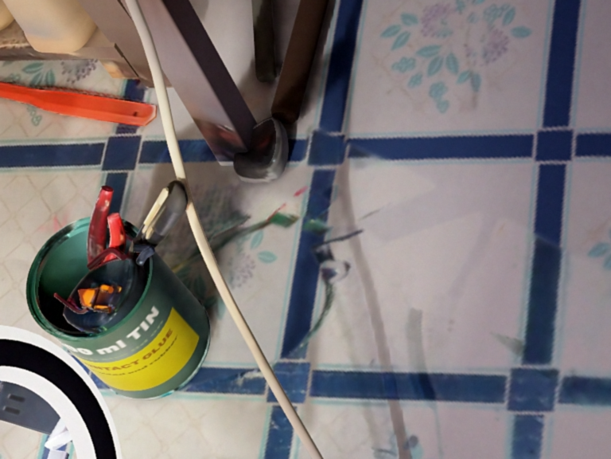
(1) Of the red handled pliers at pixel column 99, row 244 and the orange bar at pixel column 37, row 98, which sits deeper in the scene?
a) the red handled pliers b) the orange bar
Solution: b
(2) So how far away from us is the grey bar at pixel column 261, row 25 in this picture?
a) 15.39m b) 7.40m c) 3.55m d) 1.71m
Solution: d
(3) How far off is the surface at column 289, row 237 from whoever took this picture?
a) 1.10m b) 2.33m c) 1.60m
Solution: c
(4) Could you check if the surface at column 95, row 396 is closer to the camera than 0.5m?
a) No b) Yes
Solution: a
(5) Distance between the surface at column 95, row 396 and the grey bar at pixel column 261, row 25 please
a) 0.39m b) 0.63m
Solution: b
